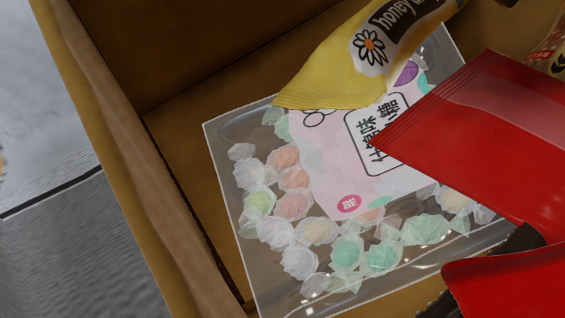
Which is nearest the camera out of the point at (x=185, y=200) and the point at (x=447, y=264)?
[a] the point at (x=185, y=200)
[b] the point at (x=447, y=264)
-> [b] the point at (x=447, y=264)
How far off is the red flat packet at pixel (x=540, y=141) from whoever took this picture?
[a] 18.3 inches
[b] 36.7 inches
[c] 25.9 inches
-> [a] 18.3 inches
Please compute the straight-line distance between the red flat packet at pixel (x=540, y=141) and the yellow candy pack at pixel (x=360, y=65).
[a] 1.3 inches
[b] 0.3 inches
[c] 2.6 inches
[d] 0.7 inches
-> [c] 2.6 inches
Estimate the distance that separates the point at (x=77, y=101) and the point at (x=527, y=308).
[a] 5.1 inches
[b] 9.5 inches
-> [a] 5.1 inches
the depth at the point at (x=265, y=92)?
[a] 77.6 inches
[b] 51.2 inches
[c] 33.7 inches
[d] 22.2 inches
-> [d] 22.2 inches
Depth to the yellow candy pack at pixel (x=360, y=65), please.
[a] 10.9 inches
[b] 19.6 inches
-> [b] 19.6 inches
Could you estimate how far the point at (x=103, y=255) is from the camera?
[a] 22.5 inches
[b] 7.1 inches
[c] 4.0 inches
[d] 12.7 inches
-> [a] 22.5 inches
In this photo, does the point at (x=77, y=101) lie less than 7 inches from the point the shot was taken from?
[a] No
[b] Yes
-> [a] No
